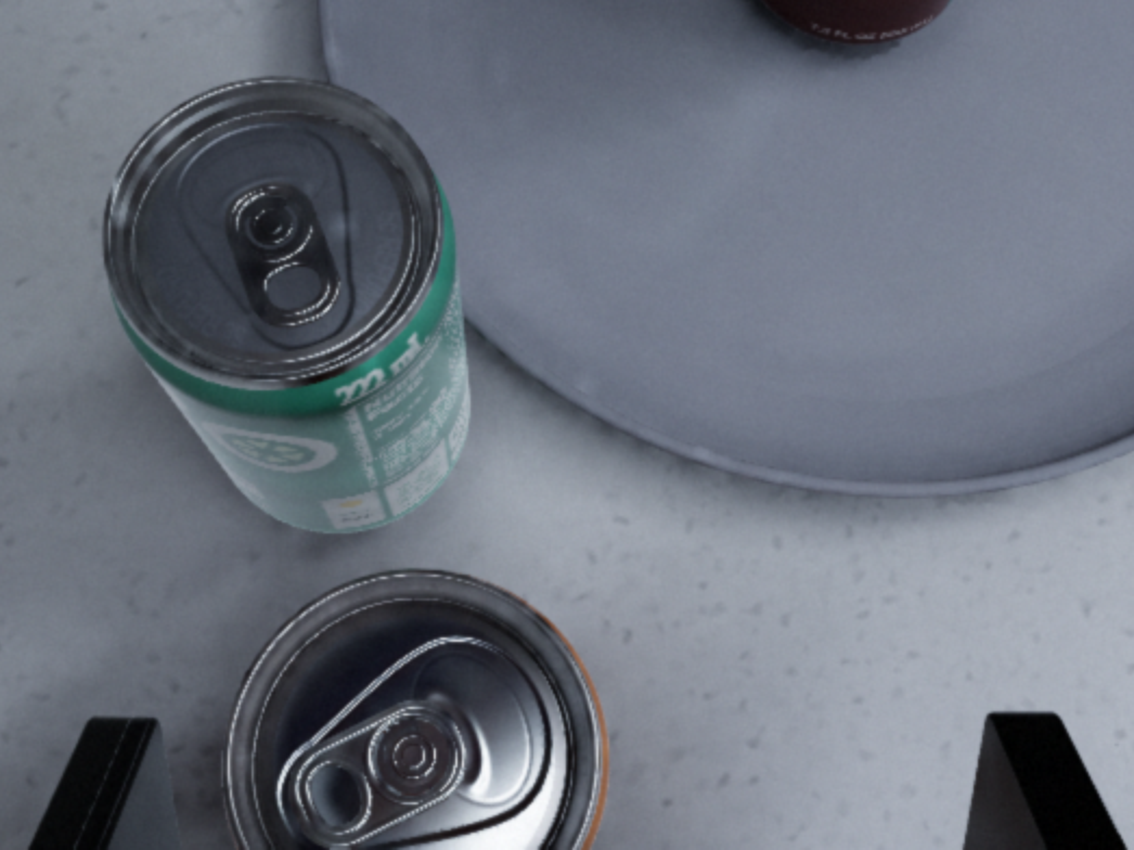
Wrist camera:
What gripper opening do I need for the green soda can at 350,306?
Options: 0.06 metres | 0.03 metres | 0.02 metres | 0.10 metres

0.06 metres

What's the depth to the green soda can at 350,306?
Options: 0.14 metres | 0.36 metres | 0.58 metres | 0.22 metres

0.22 metres

